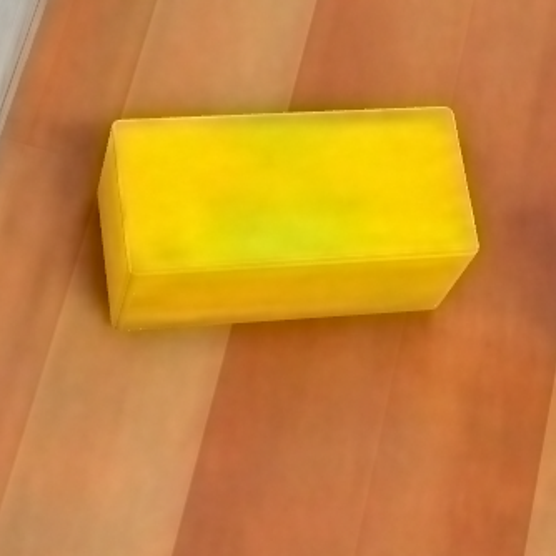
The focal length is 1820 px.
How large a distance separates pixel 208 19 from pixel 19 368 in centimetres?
7.9

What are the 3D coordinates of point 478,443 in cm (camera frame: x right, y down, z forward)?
(3.6, 3.0, 32.5)

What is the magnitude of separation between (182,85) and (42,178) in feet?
0.108

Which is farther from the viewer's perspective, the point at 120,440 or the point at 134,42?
the point at 134,42

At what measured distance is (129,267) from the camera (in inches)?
11.63

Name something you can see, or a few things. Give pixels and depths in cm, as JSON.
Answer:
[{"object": "yellow block", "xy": [333, 197], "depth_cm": 30.6}]

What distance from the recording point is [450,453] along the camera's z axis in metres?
0.324

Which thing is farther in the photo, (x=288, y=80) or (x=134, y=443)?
(x=288, y=80)

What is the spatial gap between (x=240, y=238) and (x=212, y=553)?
0.177 ft

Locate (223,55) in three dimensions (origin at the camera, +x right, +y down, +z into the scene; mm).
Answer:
(-10, -42, 345)

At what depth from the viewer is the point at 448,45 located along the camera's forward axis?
0.355 m

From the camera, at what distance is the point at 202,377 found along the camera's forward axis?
12.62 inches

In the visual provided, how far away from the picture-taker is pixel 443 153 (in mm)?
313

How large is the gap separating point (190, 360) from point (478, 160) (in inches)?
2.76

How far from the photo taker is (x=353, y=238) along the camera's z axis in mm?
304

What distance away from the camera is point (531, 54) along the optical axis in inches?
14.10

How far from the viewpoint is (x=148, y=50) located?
34.3cm
